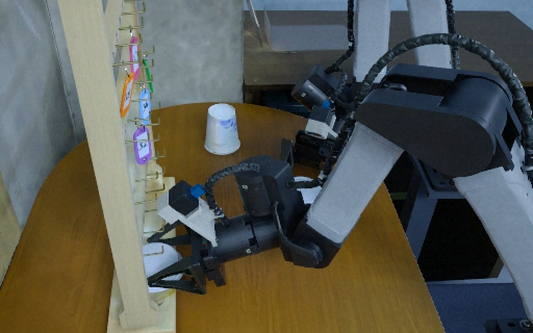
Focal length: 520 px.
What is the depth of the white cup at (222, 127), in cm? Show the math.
Real size: about 9.6 cm
Edges: (222, 104), (222, 155)
Size in the image = 155 - 104 = 51 px
Depth = focal length * real size / size in the image = 520 * 9.6 / 51 = 97.9 cm
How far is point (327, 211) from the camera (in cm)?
60.1
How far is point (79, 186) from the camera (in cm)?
88.8
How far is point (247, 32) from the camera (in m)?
1.30
